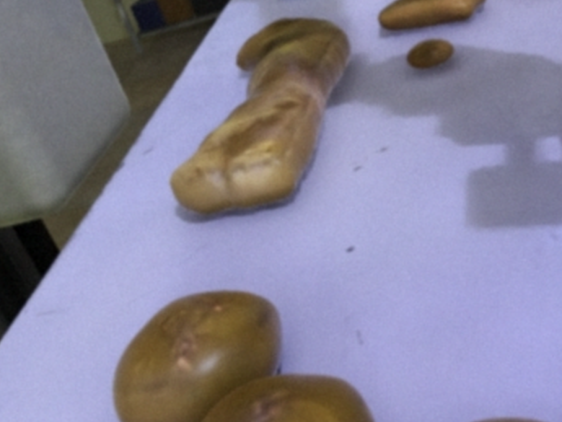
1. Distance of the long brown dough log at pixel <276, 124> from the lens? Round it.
15 in
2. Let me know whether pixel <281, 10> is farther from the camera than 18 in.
yes
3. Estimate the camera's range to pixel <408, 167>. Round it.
15 in
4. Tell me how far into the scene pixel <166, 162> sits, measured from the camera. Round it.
19 in
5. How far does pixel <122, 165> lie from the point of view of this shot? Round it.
20 in
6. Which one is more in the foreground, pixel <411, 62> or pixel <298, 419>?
pixel <298, 419>
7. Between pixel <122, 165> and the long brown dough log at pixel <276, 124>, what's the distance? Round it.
6 in
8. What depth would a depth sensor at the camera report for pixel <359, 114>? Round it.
18 in
